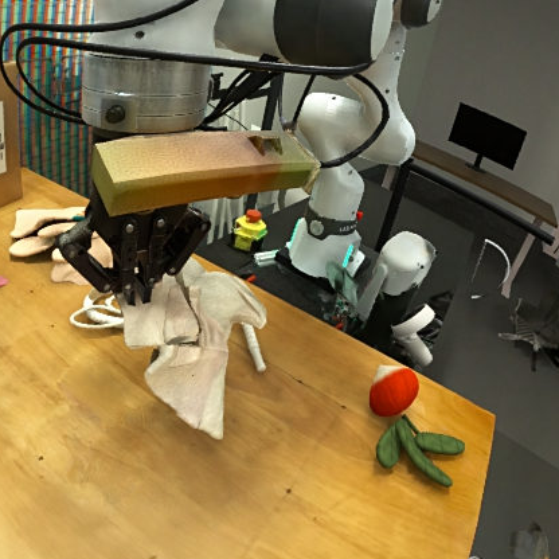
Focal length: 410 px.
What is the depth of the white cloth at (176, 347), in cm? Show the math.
Actual span ≈ 13.3 cm
Edges: (158, 397), (206, 270)
Span in the image = √((206 - 158)² + (397 - 270)²) = 136 px
Distance from the camera = focal length · actual span / span in the image = 410 · 13.3 / 136 = 40.1 cm
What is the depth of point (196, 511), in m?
0.373
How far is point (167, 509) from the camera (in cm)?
36.9
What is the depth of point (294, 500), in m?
0.400
